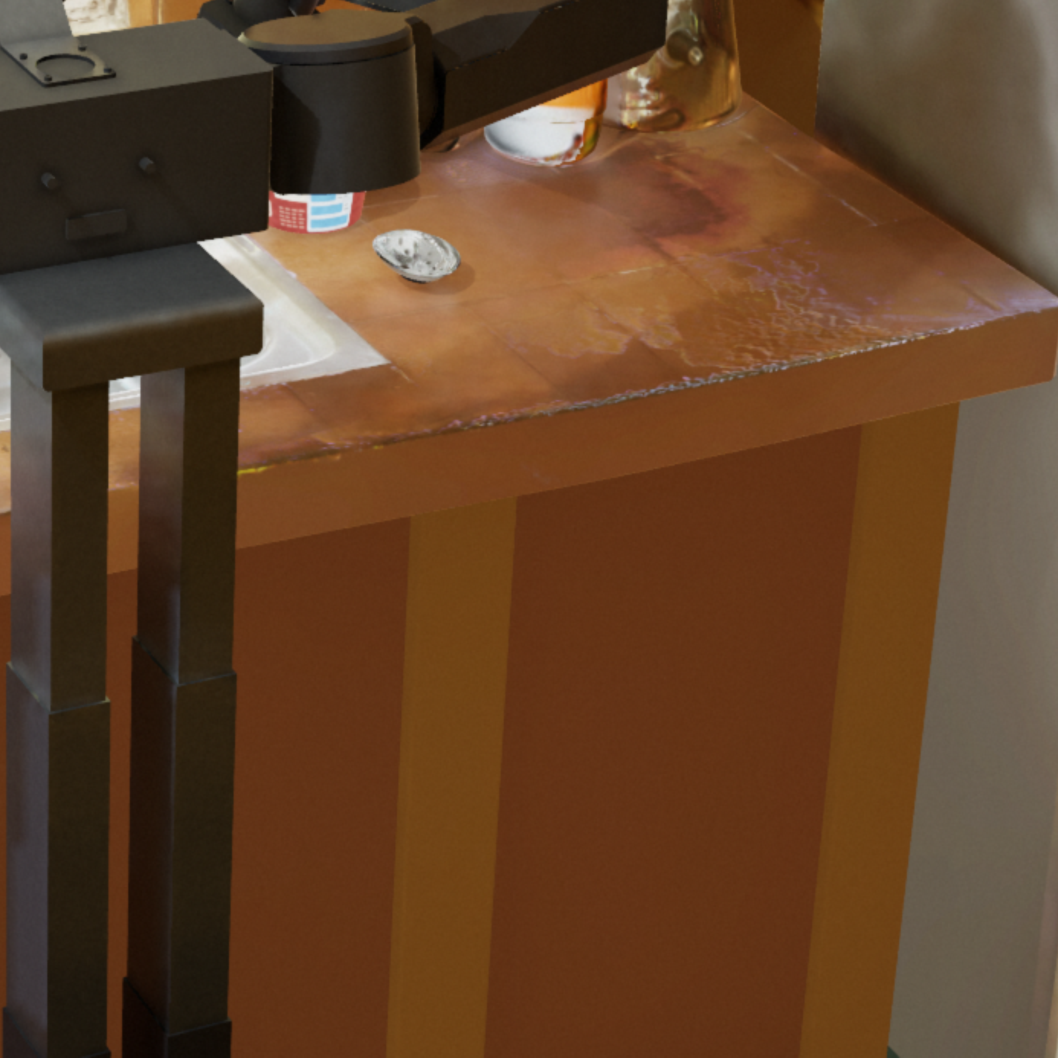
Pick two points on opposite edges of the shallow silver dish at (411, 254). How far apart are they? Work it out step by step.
Real size ≈ 7.4 cm
Edge pixels: (372, 241), (456, 269)
Size in pixels = √((456 - 372)² + (269 - 241)²) = 89 px
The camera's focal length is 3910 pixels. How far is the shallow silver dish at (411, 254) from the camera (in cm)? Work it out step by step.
Distance = focal length · real size / size in pixels = 3910 · 7.4 / 89 = 325.1 cm
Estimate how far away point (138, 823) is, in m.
2.763
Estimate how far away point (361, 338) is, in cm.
313.1
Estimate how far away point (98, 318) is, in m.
2.512
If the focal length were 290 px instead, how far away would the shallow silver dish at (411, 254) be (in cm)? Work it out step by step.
Distance = focal length · real size / size in pixels = 290 · 7.4 / 89 = 24.1 cm
